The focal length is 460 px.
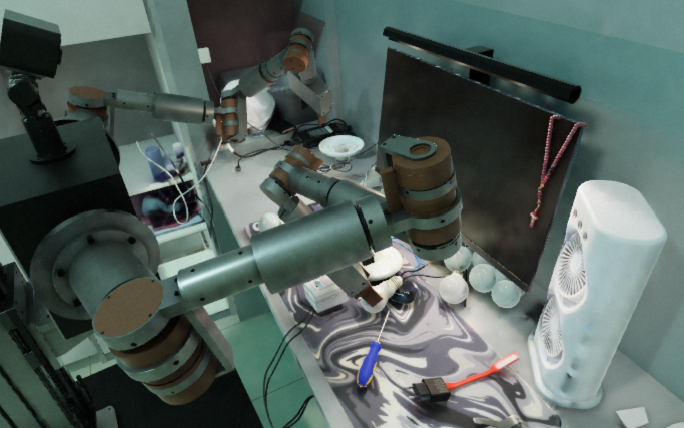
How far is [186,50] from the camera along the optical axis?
1.35m

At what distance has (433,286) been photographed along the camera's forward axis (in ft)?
3.29

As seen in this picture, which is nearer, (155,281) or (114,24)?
(155,281)

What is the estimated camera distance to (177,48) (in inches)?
52.70

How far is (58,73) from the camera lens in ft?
5.63

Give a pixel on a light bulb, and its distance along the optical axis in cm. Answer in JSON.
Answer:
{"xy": [507, 290], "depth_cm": 90.8}

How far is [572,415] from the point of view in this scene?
0.74m

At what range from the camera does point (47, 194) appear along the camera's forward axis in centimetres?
69.9

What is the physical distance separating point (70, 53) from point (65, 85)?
0.12 meters

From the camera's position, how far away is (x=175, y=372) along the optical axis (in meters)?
0.55

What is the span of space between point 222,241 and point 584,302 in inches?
52.68

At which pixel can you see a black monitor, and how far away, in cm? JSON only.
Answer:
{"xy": [494, 158], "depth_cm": 84.8}

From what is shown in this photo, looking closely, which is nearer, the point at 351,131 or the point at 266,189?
the point at 266,189

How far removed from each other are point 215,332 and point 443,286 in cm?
50.3

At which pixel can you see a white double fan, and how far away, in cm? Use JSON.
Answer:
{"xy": [579, 350], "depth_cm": 68.5}

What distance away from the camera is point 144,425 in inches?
46.94

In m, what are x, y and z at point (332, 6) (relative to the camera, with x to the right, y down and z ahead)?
(-0.028, -0.663, 1.471)

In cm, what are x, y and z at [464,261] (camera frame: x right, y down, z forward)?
(26.6, 10.2, 99.9)

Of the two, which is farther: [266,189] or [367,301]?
[367,301]

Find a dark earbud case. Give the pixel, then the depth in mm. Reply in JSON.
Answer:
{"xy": [401, 295], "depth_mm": 947}

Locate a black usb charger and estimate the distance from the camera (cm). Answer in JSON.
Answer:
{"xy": [434, 385], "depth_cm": 76.9}

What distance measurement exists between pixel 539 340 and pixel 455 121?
0.44m
